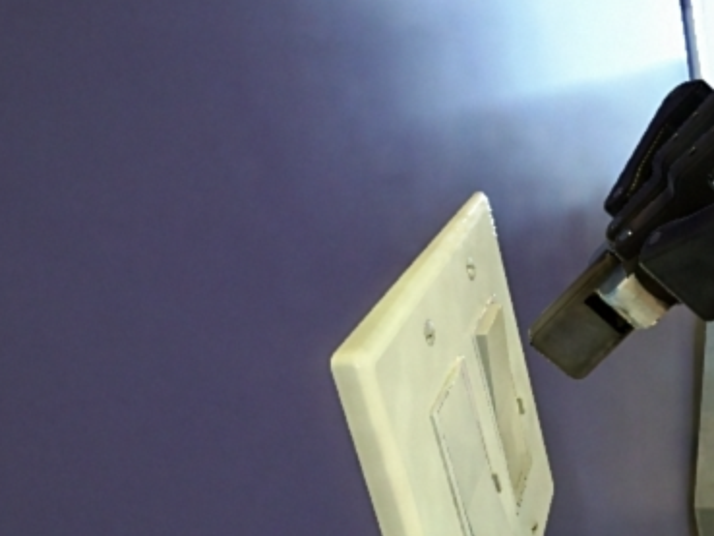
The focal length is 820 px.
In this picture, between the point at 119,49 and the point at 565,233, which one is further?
the point at 565,233

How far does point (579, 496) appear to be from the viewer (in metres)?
0.371

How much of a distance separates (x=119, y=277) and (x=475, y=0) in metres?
0.226

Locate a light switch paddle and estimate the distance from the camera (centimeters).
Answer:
(465,447), 22.1 centimeters

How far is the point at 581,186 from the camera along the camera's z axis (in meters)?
0.466

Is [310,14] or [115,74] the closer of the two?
[115,74]

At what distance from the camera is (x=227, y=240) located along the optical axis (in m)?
0.150

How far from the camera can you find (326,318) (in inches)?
7.00

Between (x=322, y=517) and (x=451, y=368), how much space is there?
0.228 ft

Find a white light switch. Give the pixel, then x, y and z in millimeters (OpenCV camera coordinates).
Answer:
[409, 455], at (12, 43, 189)

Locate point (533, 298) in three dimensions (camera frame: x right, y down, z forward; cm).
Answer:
(7.4, 1.3, 33.6)

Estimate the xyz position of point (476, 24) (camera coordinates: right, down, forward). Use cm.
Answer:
(4.6, -9.2, 30.8)

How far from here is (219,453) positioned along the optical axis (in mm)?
140

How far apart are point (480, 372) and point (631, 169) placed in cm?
8.3

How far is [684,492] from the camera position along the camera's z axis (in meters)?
0.784

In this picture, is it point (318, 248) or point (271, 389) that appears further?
point (318, 248)

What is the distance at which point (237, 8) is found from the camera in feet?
0.530

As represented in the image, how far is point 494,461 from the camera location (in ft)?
0.811

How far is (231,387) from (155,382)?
19 millimetres
